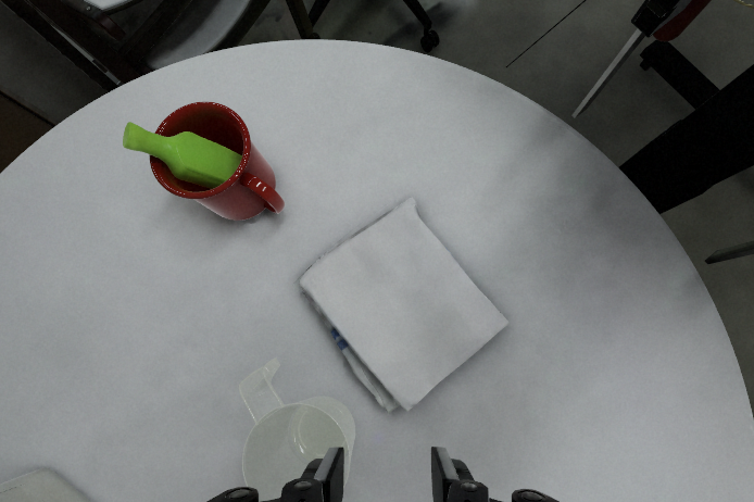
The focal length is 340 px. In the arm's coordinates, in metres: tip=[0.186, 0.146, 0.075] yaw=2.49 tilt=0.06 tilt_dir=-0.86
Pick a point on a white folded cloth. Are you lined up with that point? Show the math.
White folded cloth: at (424, 319)
Spot straight below the gripper: (396, 399)
Gap right in the image ~ 0.027 m
Gap up in the image ~ 0.076 m
Image right, in the arm's axes = (cos(yaw), sin(yaw)) = (cos(2.49), sin(2.49)) = (-0.795, 0.606)
Image up, in the arm's axes = (-sin(yaw), cos(yaw)) = (-0.606, -0.795)
Move = gap right * image right + gap up * image up = 0.027 * (-0.795, 0.606) + 0.076 * (-0.606, -0.795) = (-0.068, -0.044) m
Goal = tip + move = (0.186, 0.146) + (-0.068, -0.044) = (0.118, 0.102) m
Length of the move = sqrt((-0.068)**2 + (-0.044)**2) = 0.081 m
Lined up (within 0.02 m)? 0.081 >= 0.02, so no
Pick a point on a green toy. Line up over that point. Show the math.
Green toy: at (190, 148)
Spot straight below the gripper: (396, 399)
Gap right in the image ~ -0.182 m
Gap up in the image ~ 0.225 m
Image right, in the arm's axes = (cos(yaw), sin(yaw)) = (cos(2.49), sin(2.49)) = (-0.795, 0.606)
Image up, in the arm's axes = (-sin(yaw), cos(yaw)) = (-0.606, -0.795)
Move = gap right * image right + gap up * image up = -0.182 * (-0.795, 0.606) + 0.225 * (-0.606, -0.795) = (0.008, -0.289) m
Goal = tip + move = (0.186, 0.146) + (0.008, -0.289) = (0.194, -0.143) m
Length of the move = sqrt(0.008**2 + (-0.289)**2) = 0.289 m
Lined up to begin with (within 0.02 m)? 0.289 >= 0.02, so no
